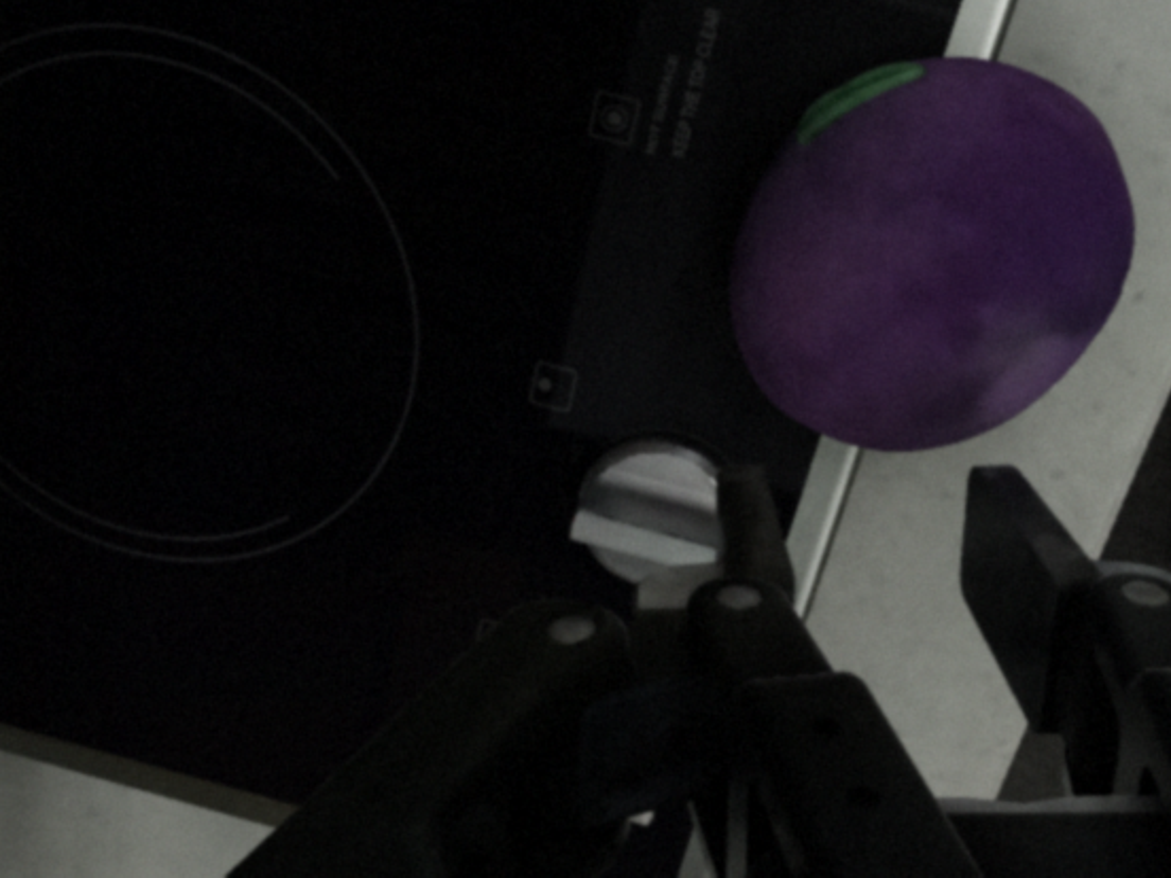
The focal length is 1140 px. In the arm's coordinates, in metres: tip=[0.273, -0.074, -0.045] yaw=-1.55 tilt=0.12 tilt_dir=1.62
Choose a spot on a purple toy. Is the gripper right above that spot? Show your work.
Purple toy: pixel (991, 266)
Spot straight below the gripper: (845, 404)
Offset right in the picture: about 0.024 m
Offset up in the picture: about 0.031 m
Picture right, in the arm's axes = (cos(yaw), sin(yaw)) = (cos(-1.55), sin(-1.55)) = (0.021, -1.000)
Picture up, in the arm's axes = (-sin(yaw), cos(yaw)) = (1.000, 0.021)
Move = offset right * picture right + offset up * picture up = 0.024 * (0.021, -1.000) + 0.031 * (1.000, 0.021) = (0.032, -0.023) m
Target = tip + move = (0.273, -0.074) + (0.032, -0.023) = (0.305, -0.097) m
Length of the move = sqrt(0.032^2 + (-0.023)^2) = 0.039 m
Lined up (within 0.02 m)? 0.039 >= 0.02, so no
